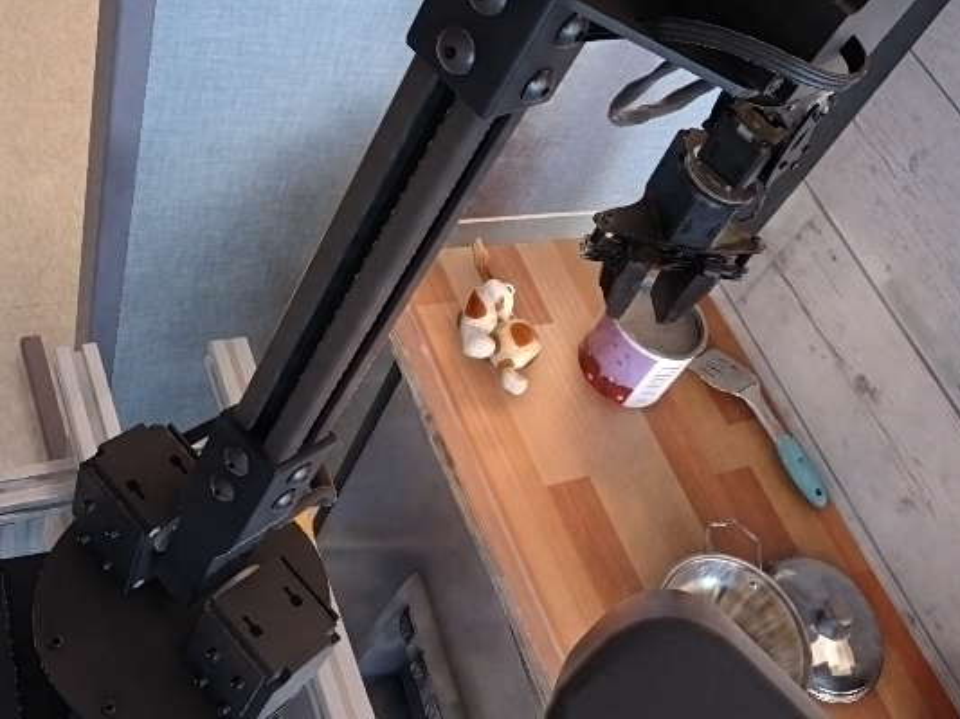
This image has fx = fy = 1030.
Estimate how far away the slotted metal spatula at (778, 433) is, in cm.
67.9
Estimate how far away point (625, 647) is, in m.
0.117
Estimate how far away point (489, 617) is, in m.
0.561
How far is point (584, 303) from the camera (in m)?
0.680
